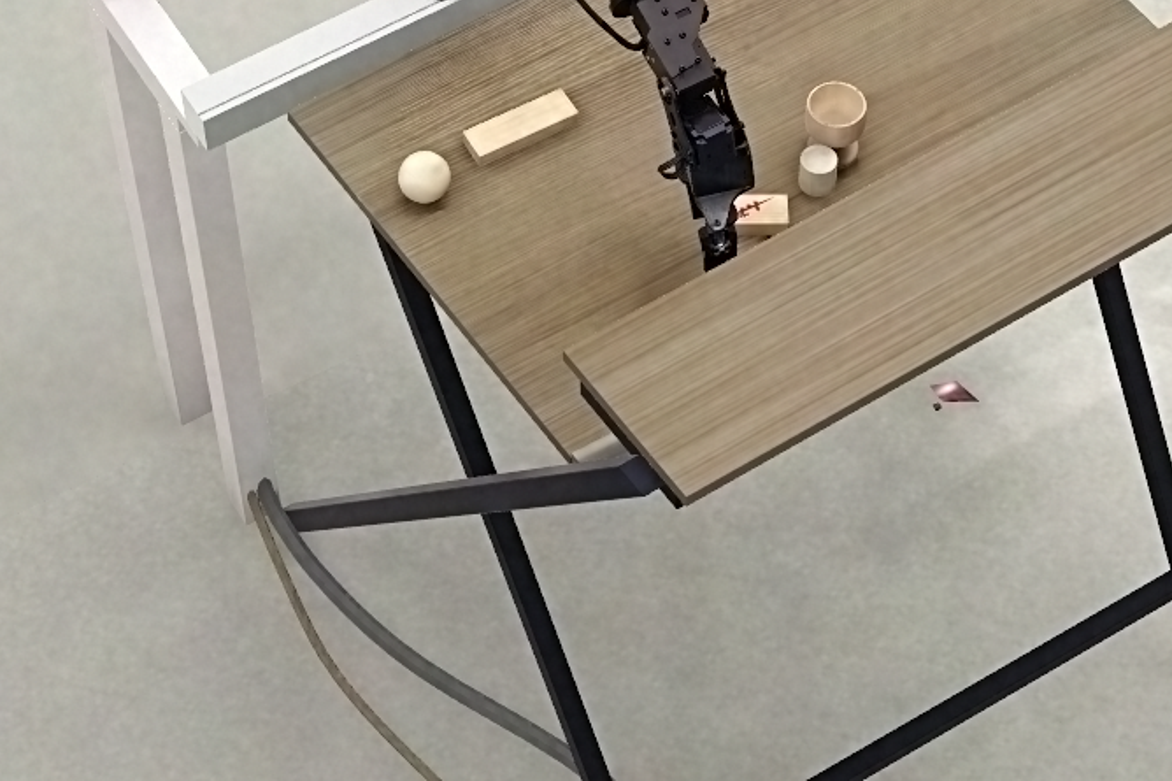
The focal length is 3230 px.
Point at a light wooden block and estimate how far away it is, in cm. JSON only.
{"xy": [504, 136], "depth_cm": 258.4}
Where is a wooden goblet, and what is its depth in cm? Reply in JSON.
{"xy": [823, 121], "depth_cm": 255.6}
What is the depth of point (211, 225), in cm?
284.7
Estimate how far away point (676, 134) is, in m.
2.363
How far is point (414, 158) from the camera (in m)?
2.539
